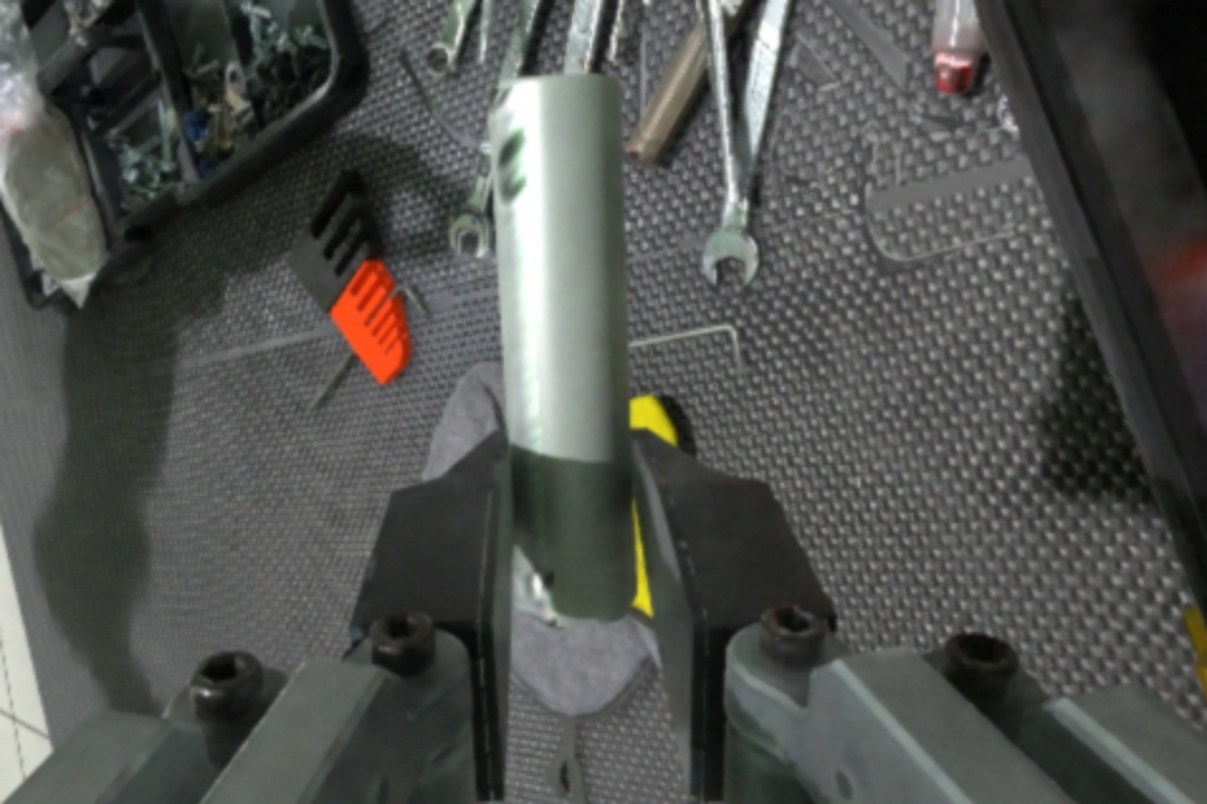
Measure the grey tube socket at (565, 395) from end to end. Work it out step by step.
True size ≈ 7.2 cm
Opposite edges: (554, 76), (573, 626)
Size in pixels = √((573 - 554)² + (626 - 76)²) = 550 px
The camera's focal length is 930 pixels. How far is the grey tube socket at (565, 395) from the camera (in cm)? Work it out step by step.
Distance = focal length × true size / size in pixels = 930 × 7.2 / 550 = 12.2 cm
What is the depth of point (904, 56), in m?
0.29
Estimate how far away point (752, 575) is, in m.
0.09
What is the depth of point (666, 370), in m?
0.36
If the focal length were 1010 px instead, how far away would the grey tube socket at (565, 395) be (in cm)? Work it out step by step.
Distance = focal length × true size / size in pixels = 1010 × 7.2 / 550 = 13.2 cm
